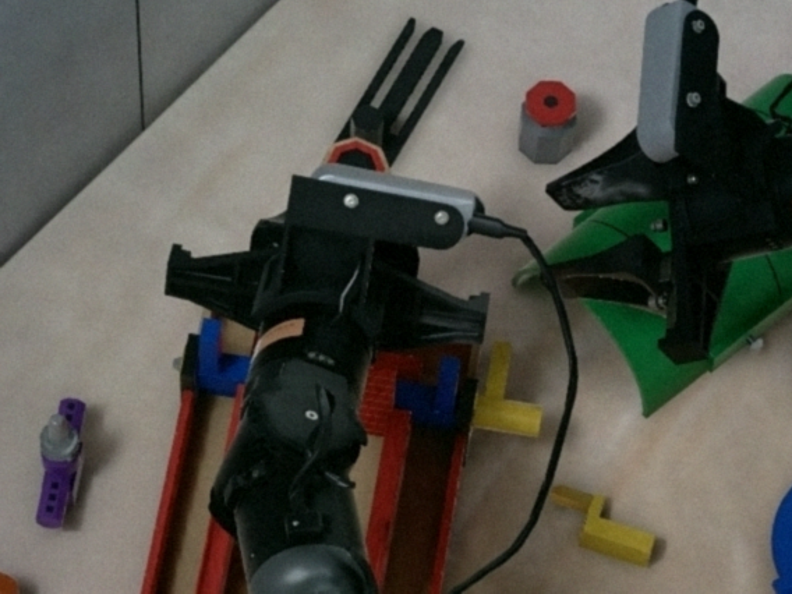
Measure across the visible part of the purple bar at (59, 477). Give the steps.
Actual size ≈ 7.4 cm
Endpoints: (57, 528), (64, 398)
Apparent size = √((64 − 57)² + (528 − 398)²) = 130 px
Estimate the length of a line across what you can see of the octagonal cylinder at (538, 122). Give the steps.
Actual size ≈ 3.2 cm
Endpoints: (518, 122), (575, 122)
Apparent size = 575 − 518 = 57 px
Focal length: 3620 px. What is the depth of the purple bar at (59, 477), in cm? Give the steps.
Distance = focal length × actual size / apparent size = 3620 × 7.4 / 130 = 206.1 cm
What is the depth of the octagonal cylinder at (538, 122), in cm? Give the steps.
Distance = focal length × actual size / apparent size = 3620 × 3.2 / 57 = 203.2 cm
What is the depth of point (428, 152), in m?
2.080
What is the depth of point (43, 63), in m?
1.930
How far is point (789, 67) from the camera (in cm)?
212.0
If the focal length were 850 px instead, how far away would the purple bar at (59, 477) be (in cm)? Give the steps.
Distance = focal length × actual size / apparent size = 850 × 7.4 / 130 = 48.4 cm
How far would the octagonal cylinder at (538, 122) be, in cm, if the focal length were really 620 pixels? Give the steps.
Distance = focal length × actual size / apparent size = 620 × 3.2 / 57 = 34.8 cm
